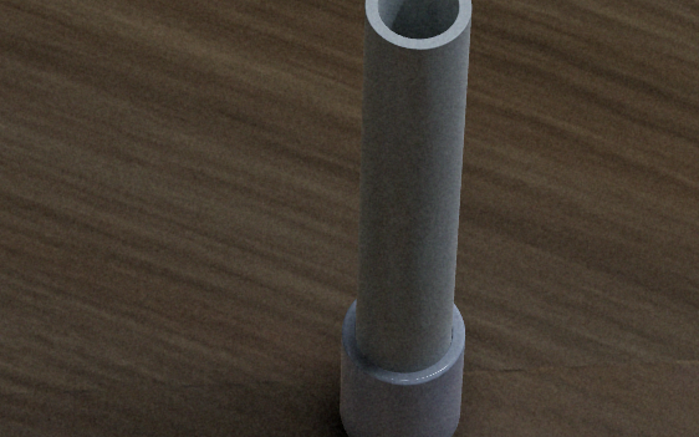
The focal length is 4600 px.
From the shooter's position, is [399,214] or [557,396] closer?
[399,214]

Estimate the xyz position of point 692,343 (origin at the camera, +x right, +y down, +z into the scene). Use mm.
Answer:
(96, 35, 1286)

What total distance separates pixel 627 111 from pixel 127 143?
0.475 ft

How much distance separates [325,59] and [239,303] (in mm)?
88

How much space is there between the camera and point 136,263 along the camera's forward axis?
1298 millimetres

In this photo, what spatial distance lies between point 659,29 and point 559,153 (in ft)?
0.177

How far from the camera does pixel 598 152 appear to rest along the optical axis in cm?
132.1

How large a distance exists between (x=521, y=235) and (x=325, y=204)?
57 millimetres

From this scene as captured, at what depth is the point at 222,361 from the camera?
1.281 m

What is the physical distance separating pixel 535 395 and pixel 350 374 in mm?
64

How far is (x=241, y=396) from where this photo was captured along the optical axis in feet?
4.181

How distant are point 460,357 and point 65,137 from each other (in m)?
0.153

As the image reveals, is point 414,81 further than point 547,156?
No

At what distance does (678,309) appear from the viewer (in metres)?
1.292

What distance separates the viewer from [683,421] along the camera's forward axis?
127.2 cm

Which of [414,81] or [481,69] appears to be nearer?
[414,81]

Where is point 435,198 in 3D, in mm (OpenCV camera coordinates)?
(22, -5, 1163)

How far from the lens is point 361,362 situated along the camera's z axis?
1.231m

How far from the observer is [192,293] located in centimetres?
129.3

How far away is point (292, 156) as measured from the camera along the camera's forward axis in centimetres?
131.9

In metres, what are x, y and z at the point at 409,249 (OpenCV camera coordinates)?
(0.015, 0.008, 1.180)
